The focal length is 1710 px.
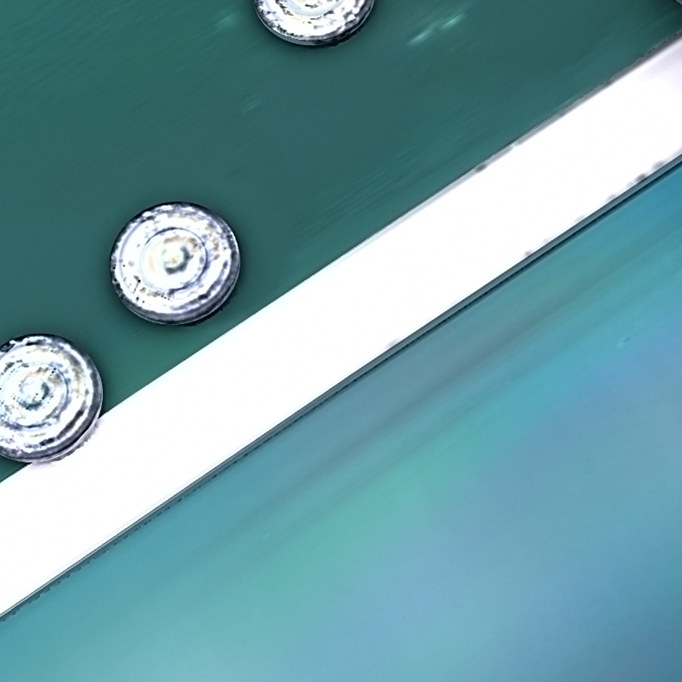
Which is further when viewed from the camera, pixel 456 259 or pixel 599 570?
pixel 456 259

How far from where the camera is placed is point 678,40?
64.5 centimetres

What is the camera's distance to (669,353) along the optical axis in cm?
60.5

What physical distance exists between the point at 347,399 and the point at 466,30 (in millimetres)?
154

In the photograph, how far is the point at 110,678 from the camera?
575 mm

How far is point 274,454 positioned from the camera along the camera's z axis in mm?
600

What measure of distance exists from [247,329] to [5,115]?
0.132 metres

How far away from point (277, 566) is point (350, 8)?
21.6 centimetres

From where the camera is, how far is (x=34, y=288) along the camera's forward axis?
62.6 cm

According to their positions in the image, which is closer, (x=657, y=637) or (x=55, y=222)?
(x=657, y=637)

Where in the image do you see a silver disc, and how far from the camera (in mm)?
(52,416), 598 mm

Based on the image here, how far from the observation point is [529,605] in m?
0.575

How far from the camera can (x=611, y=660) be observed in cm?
56.7

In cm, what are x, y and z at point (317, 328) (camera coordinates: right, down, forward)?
(-0.8, -0.4, 61.2)

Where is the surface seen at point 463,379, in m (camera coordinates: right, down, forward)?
(0.043, 0.014, 0.606)

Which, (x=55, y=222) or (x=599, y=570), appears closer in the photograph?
(x=599, y=570)

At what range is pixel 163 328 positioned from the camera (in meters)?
0.617

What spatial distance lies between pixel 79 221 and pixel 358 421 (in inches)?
5.11
